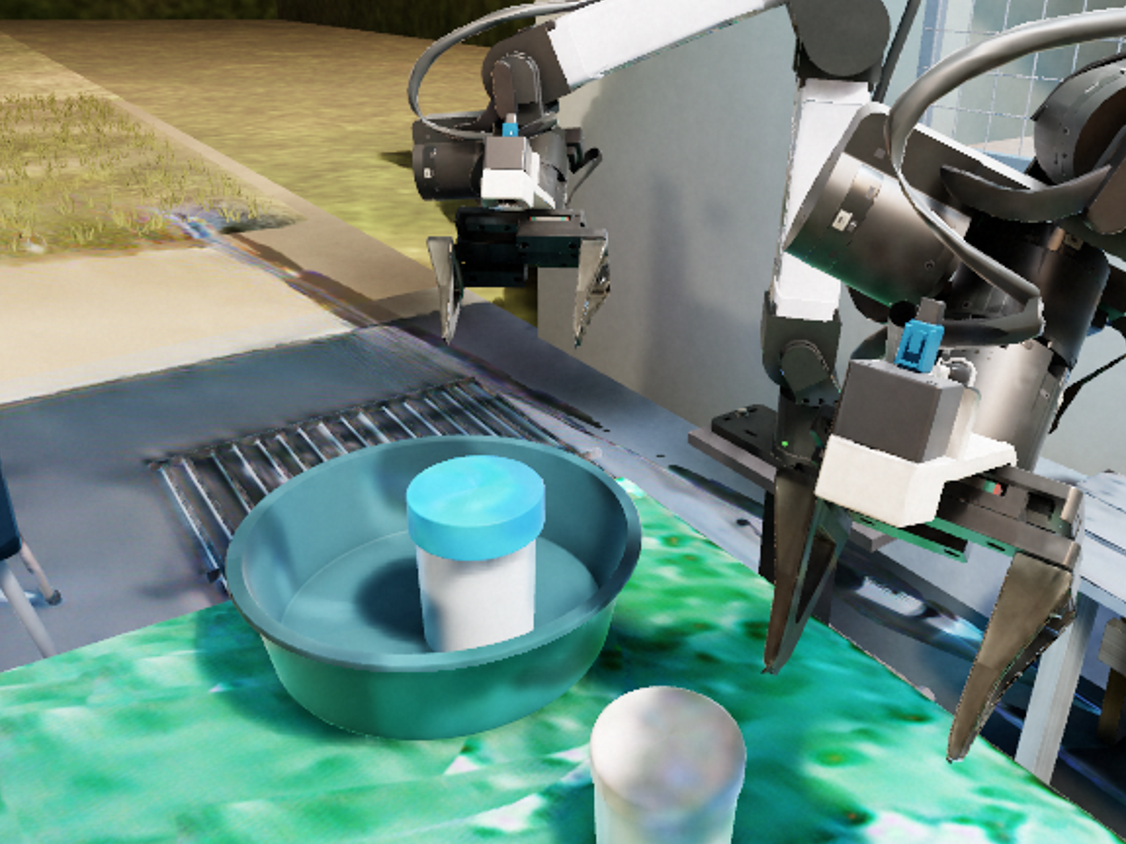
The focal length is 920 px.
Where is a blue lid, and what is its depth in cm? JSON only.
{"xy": [466, 526], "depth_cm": 53.6}
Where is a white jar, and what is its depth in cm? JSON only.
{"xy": [679, 749], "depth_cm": 43.9}
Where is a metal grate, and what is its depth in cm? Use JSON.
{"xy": [303, 428], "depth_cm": 215.0}
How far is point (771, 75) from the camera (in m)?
1.79
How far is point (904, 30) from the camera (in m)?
0.69
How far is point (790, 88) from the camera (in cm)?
176.2
